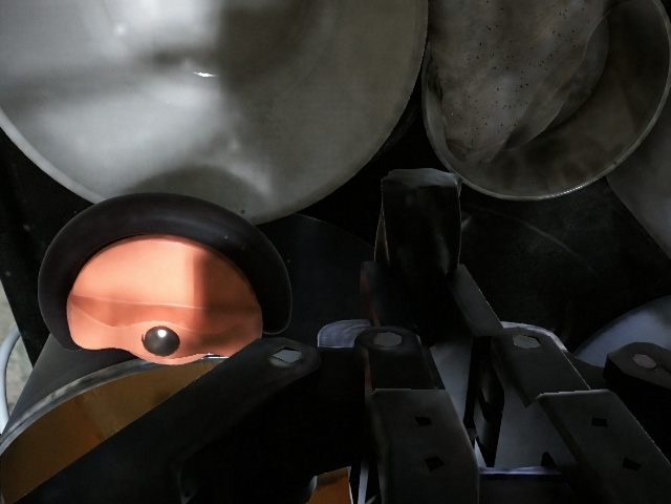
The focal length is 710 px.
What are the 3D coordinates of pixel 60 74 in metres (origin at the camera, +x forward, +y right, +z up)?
(0.279, -0.109, 0.070)

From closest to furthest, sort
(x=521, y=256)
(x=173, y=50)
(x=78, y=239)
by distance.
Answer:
1. (x=78, y=239)
2. (x=173, y=50)
3. (x=521, y=256)

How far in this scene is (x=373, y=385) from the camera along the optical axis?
11.0cm

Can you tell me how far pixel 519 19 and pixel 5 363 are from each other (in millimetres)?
333

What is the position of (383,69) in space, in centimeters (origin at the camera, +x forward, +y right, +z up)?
(26.8, 1.8, 6.9)

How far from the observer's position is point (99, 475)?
0.087m

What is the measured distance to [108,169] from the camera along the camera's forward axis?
0.917ft

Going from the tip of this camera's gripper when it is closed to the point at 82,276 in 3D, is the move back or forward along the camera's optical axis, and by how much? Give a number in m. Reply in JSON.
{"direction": "forward", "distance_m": 0.052}

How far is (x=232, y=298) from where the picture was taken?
9.01 inches

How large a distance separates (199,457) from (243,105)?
0.243m

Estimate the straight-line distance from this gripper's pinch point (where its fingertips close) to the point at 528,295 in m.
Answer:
0.277

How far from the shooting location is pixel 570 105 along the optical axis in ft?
1.185

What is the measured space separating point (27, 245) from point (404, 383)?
1.076ft

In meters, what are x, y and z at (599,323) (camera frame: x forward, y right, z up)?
(0.445, 0.166, -0.045)

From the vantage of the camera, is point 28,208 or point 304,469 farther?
point 28,208

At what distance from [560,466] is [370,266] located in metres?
0.073

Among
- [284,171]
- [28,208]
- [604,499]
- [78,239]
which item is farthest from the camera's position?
[28,208]

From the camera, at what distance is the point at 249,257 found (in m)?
0.224

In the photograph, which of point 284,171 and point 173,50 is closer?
point 284,171

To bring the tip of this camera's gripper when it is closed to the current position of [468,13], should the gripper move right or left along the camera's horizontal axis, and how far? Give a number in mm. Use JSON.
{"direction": "right", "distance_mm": 33}

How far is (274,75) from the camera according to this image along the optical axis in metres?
0.318

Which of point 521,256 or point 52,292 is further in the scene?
point 521,256

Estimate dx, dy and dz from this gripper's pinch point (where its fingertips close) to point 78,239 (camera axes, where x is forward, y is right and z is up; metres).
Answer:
(0.047, -0.097, 0.016)

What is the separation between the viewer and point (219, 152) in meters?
0.304

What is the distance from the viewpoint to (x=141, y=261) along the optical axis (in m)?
0.220

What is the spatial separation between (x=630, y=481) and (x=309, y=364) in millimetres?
51

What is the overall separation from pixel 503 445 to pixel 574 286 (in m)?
0.328
